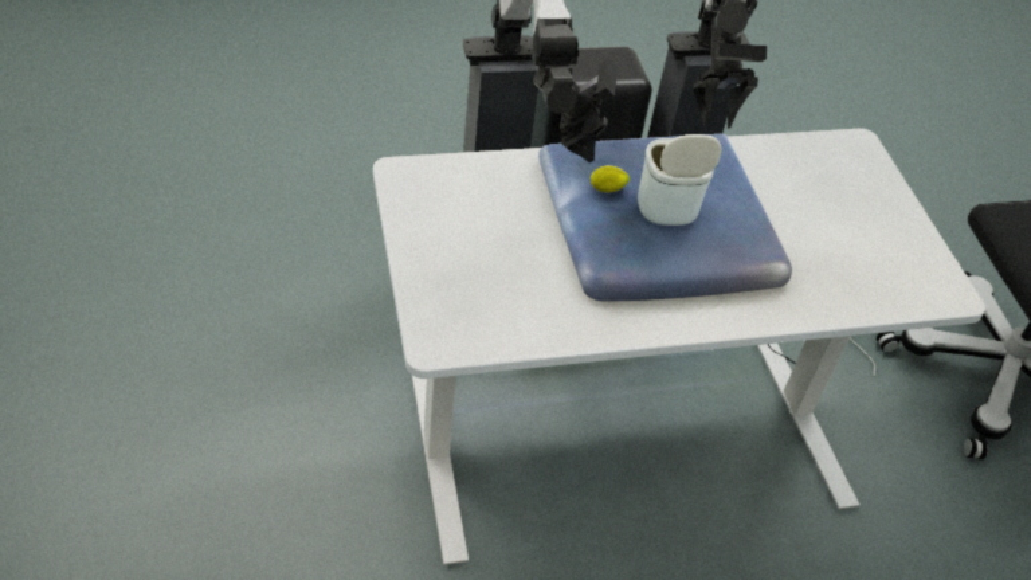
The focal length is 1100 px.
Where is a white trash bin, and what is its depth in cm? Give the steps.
Position in the image: (681, 179)
Edges: (643, 172), (708, 184)
Size in the image = sqrt((708 - 643)^2 + (184 - 172)^2) = 66 px
Real size ≈ 13.1 cm
Depth = focal length * real size / size in the image = 1100 * 13.1 / 66 = 218.3 cm
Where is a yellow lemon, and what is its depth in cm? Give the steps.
Position in the image: (606, 184)
Edges: (590, 179), (629, 179)
Size in the image = 629 - 590 = 39 px
Real size ≈ 8.1 cm
Depth = focal length * real size / size in the image = 1100 * 8.1 / 39 = 228.5 cm
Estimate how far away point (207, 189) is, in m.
3.26
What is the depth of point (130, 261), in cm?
303.9
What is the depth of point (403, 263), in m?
2.18
